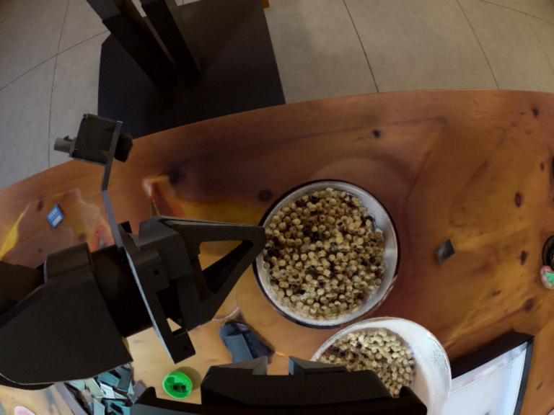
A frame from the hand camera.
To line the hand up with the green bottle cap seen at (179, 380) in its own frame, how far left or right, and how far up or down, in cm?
Left: 10.2 cm, down: 6.9 cm
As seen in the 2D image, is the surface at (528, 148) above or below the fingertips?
Above
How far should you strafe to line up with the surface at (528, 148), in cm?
Right: 33.2 cm
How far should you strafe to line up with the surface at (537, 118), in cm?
Right: 37.0 cm
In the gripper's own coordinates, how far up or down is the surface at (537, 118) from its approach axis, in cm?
Up: 23.9 cm
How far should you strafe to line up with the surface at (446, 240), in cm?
Right: 17.5 cm
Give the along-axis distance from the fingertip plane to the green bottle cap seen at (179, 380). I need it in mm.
80 mm
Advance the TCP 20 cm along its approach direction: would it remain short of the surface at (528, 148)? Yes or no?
No
